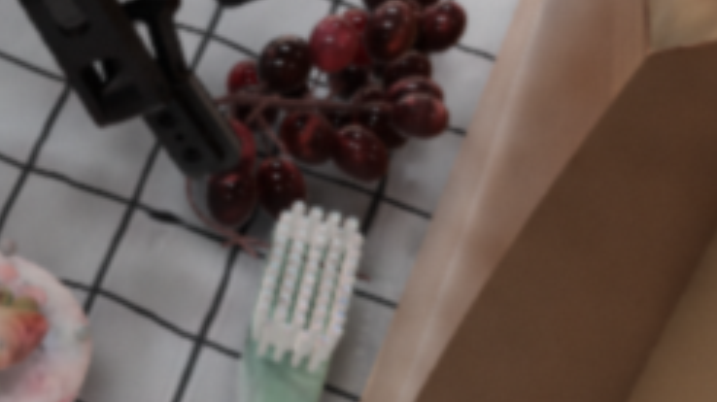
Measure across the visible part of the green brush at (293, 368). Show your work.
True size ≈ 2.8 cm
Opposite edges: (241, 356), (326, 377)
Size in pixels = √((326 - 241)² + (377 - 356)²) = 88 px
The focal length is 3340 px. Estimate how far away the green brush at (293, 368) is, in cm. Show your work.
Depth = focal length · true size / size in pixels = 3340 · 2.8 / 88 = 106.3 cm
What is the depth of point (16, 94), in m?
1.16
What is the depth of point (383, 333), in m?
1.11
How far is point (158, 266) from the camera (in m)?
1.11
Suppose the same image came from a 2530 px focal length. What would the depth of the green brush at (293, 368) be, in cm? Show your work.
Depth = focal length · true size / size in pixels = 2530 · 2.8 / 88 = 80.5 cm
